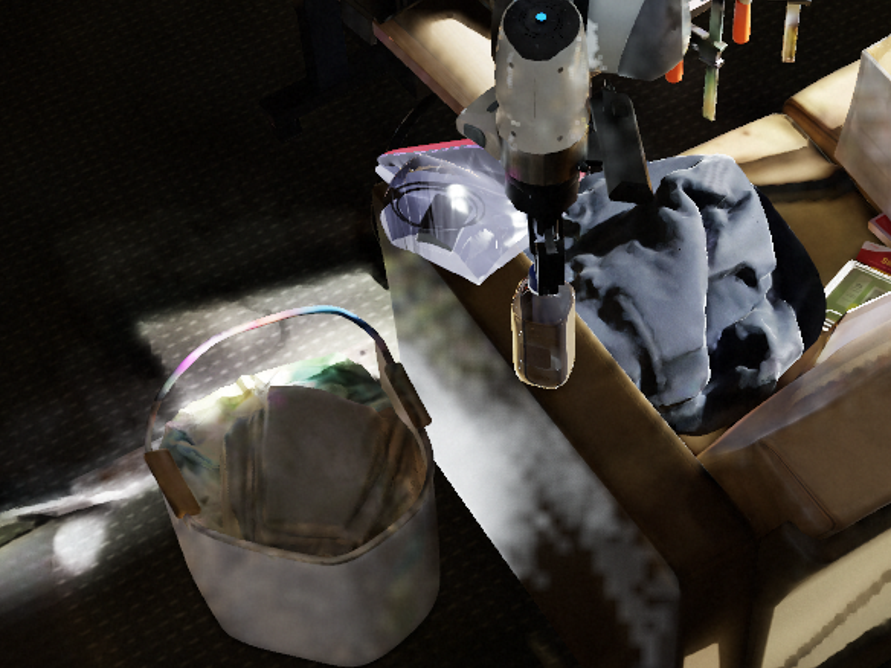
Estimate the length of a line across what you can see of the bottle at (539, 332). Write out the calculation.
True span ~ 7.1 cm
Edge pixels: (512, 332), (574, 332)
Span in the image = 574 - 512 = 62 px
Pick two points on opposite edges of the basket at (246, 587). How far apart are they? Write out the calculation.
True span ~ 38.5 cm
Edge pixels: (180, 544), (431, 442)
Span in the image = sqrt((431 - 180)**2 + (544 - 442)**2) = 271 px
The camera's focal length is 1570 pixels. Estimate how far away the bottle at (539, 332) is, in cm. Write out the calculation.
Depth = focal length * true span / span in the image = 1570 * 7.1 / 62 = 179.8 cm
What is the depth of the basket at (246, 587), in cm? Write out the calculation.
Depth = focal length * true span / span in the image = 1570 * 38.5 / 271 = 223.0 cm
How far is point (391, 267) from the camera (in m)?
2.119
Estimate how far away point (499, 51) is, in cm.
141.1
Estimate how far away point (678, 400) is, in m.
1.942
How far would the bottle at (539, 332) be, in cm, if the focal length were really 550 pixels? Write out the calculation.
Depth = focal length * true span / span in the image = 550 * 7.1 / 62 = 63.0 cm
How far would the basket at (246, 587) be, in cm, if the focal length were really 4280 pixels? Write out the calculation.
Depth = focal length * true span / span in the image = 4280 * 38.5 / 271 = 608.0 cm
